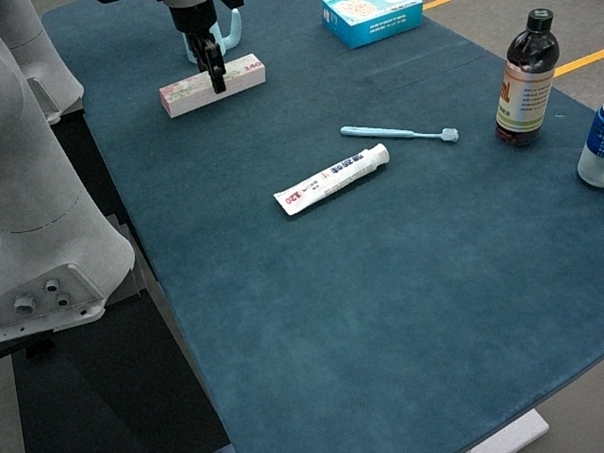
The white toothpaste tube at [291, 197] is at a depth of eighty centimetres.
The vector from the dark brown bottle at [533, 73] to the light blue toothbrush at [361, 131] has a length of twenty-seven centimetres.
The distance separating the spot at pixel [165, 88] and the white toothpaste tube at [291, 197] is roughly thirty-nine centimetres.
